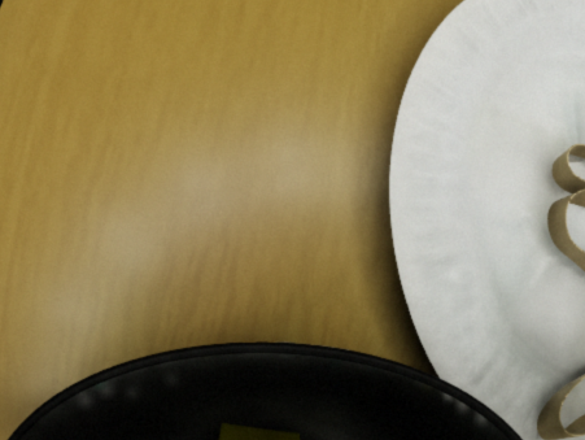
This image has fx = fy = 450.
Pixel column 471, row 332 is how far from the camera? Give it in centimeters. approximately 15 cm
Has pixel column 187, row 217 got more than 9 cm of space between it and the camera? yep
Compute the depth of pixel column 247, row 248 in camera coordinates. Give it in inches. approximately 6 in
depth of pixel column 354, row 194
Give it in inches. approximately 7 in
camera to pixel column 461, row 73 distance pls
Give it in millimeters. approximately 160 mm
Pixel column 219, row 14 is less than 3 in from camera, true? nope
